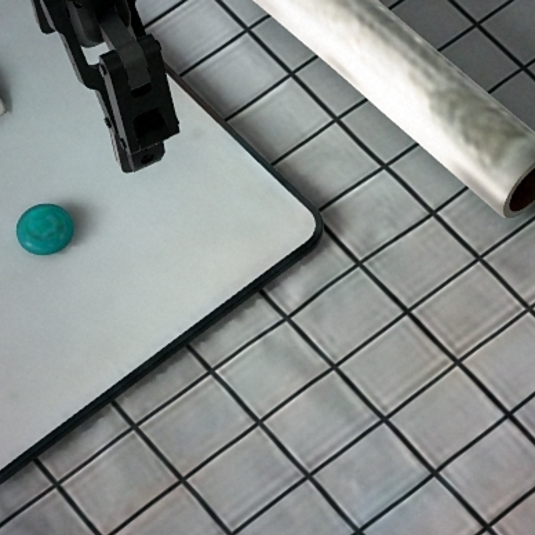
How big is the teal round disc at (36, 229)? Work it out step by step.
True size ≈ 2.9 cm
Endpoints: (16, 229), (74, 229)
Apparent size = 74 − 16 = 58 px
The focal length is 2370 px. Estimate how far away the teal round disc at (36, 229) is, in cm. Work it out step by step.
Depth = focal length × true size / apparent size = 2370 × 2.9 / 58 = 118.5 cm
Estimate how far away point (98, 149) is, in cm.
122.7
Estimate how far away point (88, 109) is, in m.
1.240
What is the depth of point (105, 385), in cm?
115.5
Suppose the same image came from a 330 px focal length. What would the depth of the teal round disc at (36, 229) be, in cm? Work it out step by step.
Depth = focal length × true size / apparent size = 330 × 2.9 / 58 = 16.5 cm
